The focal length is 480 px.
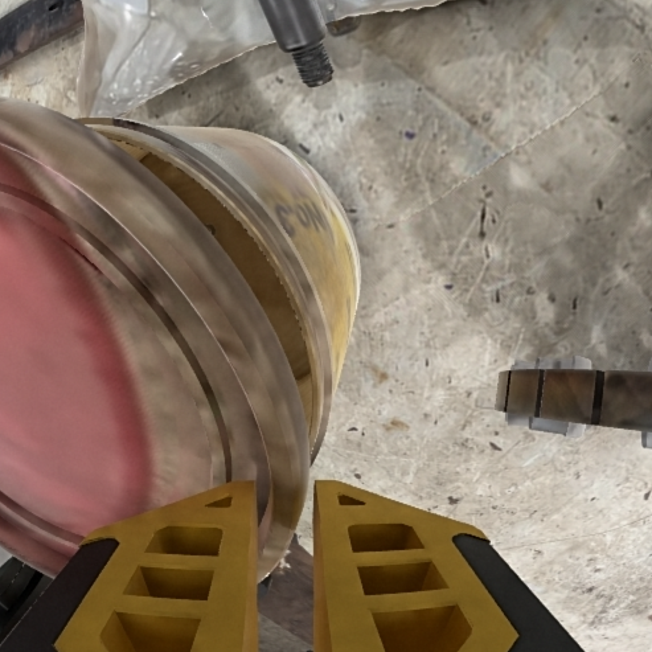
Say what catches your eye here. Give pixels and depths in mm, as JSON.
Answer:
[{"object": "segmented disc", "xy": [544, 401], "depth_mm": 117}]

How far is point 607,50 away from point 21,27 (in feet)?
0.917

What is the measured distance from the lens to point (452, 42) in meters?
0.168

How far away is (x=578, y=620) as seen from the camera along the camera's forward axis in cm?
28.1

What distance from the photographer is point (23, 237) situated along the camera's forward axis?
0.083 m

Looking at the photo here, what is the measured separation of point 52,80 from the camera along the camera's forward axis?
0.667ft

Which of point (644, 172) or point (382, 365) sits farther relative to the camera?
point (382, 365)

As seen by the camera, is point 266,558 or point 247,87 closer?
point 266,558

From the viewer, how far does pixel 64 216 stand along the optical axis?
0.251 ft

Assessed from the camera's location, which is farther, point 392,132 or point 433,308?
point 433,308

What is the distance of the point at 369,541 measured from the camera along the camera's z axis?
75 mm

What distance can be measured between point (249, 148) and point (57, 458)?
113 millimetres

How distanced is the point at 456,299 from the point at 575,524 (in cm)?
16.3

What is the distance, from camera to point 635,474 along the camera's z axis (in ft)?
0.740

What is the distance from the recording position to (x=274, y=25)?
0.439 feet

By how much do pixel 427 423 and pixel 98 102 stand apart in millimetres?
211

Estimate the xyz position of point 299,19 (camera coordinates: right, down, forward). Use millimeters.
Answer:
(-7, -96, 131)

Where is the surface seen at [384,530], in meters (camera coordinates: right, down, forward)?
(0.010, 0.033, 0.074)
